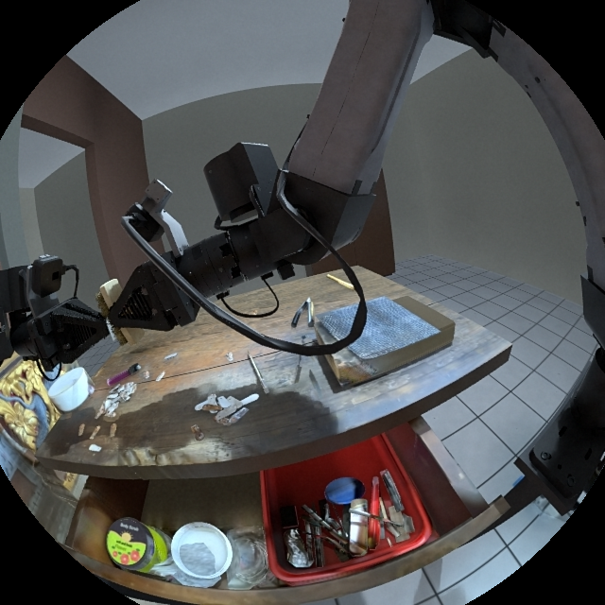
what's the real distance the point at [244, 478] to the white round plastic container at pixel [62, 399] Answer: 0.361m or so.
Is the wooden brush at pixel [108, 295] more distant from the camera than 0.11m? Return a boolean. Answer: True
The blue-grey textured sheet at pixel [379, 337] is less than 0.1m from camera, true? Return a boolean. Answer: False
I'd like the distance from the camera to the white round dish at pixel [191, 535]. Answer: About 0.192m from the camera.
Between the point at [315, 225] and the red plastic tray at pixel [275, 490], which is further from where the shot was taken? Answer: The red plastic tray at pixel [275, 490], by depth.
